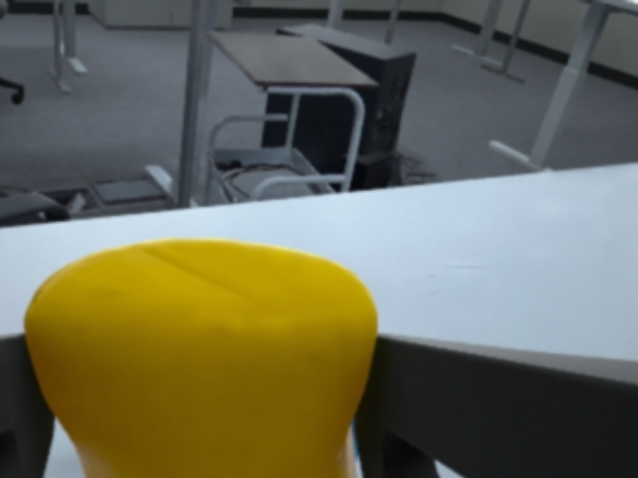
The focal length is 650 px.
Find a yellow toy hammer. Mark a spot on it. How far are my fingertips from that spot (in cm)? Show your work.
Where the fingertips would meet: pixel (204, 380), depth ≈ 8.5 cm
Yellow toy hammer: pixel (164, 378), depth ≈ 6.6 cm
Forward = object depth − fingertip depth = 6.6 − 8.5 = -1.9 cm
Right of the fingertips ≈ -0.3 cm
Down from the fingertips ≈ -0.3 cm
Straight-line distance = √(forward² + right² + down²) = √((-1.9)² + (-0.3)² + (-0.3)²) = 1.9 cm
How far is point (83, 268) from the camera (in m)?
0.076
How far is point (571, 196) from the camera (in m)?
0.685
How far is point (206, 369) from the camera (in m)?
0.066
